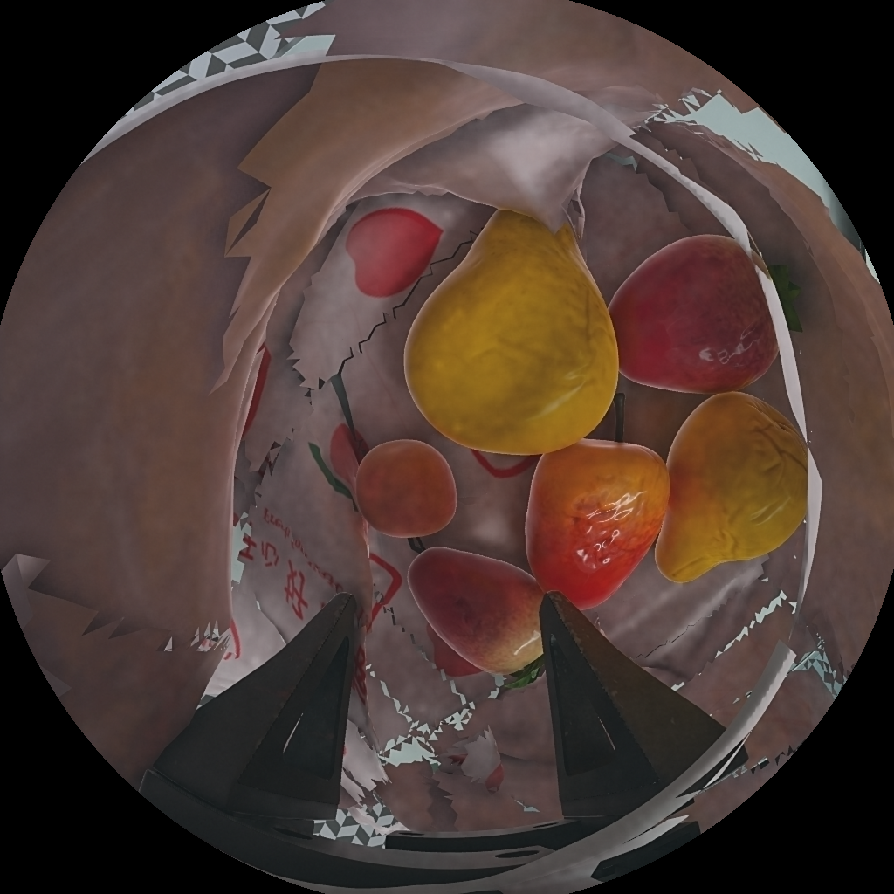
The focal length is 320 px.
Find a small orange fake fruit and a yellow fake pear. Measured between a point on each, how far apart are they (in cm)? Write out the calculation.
Small orange fake fruit: at (388, 472), depth ≈ 10.6 cm
Yellow fake pear: at (523, 388), depth ≈ 7.4 cm
Difference across the image ≈ 4.4 cm
Depth difference = 10.6 − 7.4 = 3.2 cm
Straight-line distance = √(difference across the image² + depth difference²) = √(4.4² + 3.2²) = 5.4 cm
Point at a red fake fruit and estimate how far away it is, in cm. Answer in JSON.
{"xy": [622, 500], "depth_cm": 8.2}
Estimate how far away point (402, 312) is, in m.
0.120
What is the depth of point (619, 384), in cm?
11.4
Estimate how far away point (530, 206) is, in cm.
6.7
